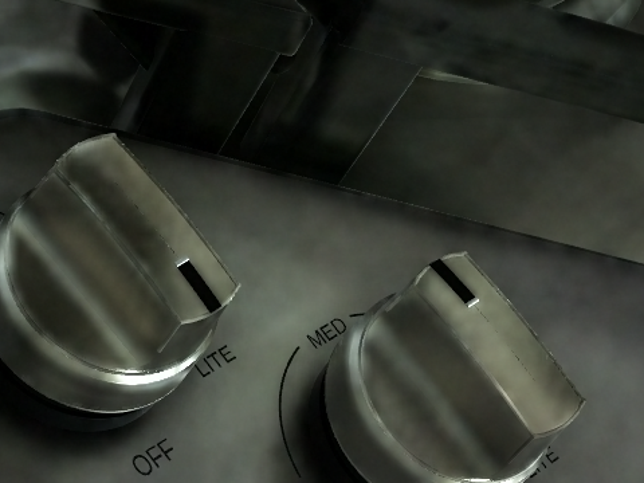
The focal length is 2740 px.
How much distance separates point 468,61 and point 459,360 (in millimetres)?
75

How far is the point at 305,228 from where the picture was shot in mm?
533

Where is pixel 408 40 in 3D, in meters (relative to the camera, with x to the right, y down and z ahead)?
(0.017, -0.039, 0.531)

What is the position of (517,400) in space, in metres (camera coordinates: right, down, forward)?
(0.034, 0.028, 0.483)

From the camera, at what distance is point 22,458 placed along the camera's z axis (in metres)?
0.478

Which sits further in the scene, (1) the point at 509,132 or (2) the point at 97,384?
(1) the point at 509,132

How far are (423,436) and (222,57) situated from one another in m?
0.090

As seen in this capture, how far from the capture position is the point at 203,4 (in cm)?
51.8

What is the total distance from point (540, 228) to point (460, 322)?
118mm

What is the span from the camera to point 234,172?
0.533 m

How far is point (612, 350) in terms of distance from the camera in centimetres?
55.2

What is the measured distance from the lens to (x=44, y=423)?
48.4cm

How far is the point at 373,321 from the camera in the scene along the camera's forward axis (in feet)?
1.629

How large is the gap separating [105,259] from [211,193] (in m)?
0.064

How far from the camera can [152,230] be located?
467 millimetres

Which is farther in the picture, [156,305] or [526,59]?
[526,59]

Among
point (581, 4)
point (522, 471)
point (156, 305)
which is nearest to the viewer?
point (156, 305)
